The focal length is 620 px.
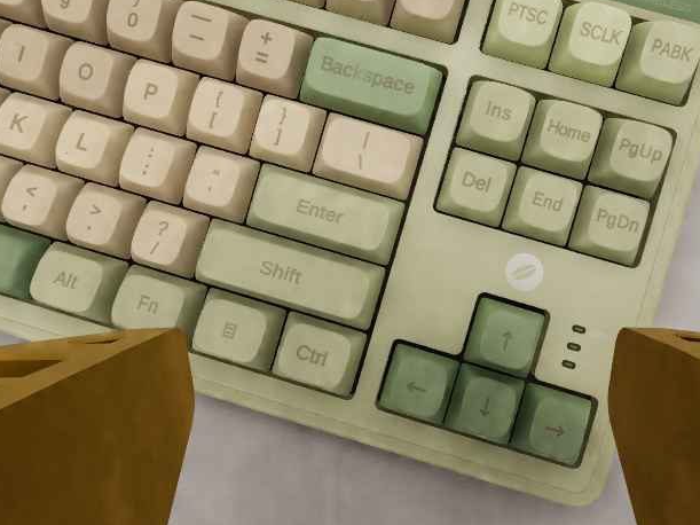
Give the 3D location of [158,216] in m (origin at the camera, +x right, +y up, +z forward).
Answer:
(-0.052, 0.013, 0.174)

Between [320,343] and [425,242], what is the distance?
4.0 centimetres

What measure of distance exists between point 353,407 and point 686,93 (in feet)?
0.415

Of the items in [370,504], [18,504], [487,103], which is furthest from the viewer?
[370,504]

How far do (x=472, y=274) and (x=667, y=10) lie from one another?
0.293 feet

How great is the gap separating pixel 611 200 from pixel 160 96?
0.411 ft

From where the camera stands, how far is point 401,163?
0.165 m

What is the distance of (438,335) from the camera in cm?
16.9

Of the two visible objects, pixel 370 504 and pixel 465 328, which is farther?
pixel 370 504

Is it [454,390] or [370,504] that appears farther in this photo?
[370,504]

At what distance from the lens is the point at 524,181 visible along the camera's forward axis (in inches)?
6.38

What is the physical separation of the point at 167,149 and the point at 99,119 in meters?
0.023

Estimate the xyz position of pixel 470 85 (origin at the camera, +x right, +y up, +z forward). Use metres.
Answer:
(0.035, 0.051, 0.176)

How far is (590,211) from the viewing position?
0.160m

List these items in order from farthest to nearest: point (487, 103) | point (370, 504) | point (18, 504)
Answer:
1. point (370, 504)
2. point (487, 103)
3. point (18, 504)

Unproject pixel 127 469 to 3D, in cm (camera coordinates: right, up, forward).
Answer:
(-2.4, -2.2, 6.9)

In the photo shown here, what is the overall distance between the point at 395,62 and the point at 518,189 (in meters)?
0.047

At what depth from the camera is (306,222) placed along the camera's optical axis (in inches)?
6.62

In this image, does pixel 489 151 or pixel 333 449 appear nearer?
pixel 489 151

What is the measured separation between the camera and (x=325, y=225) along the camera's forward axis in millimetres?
168

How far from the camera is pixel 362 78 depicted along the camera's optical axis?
166mm

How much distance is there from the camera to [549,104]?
159 millimetres

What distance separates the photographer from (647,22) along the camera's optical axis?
0.514ft
